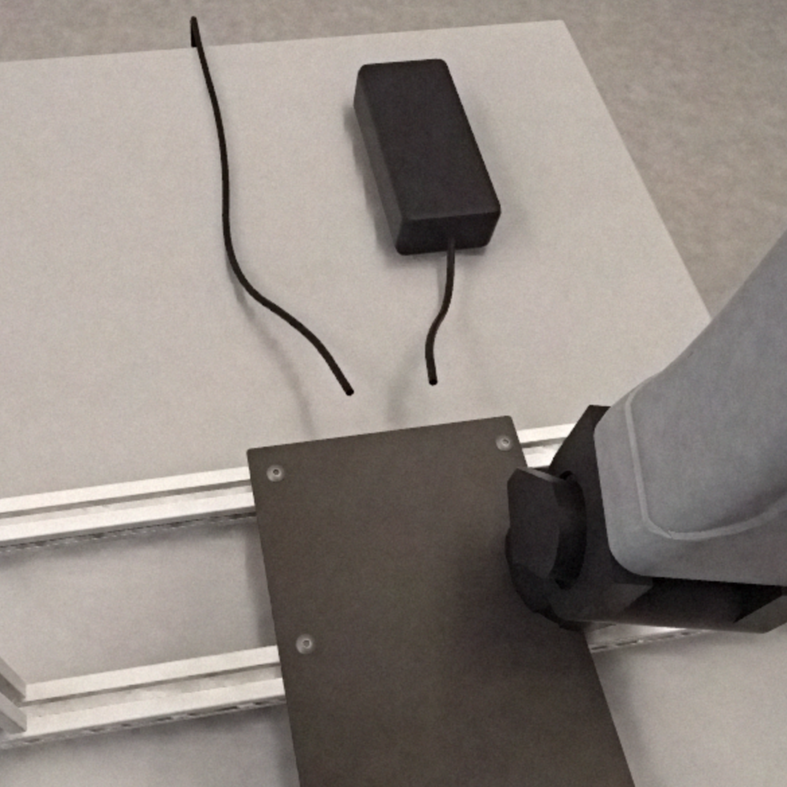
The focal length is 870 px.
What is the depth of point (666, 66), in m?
1.528
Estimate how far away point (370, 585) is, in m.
0.385
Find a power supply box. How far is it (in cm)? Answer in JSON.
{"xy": [436, 197], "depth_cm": 48.7}
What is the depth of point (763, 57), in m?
1.551
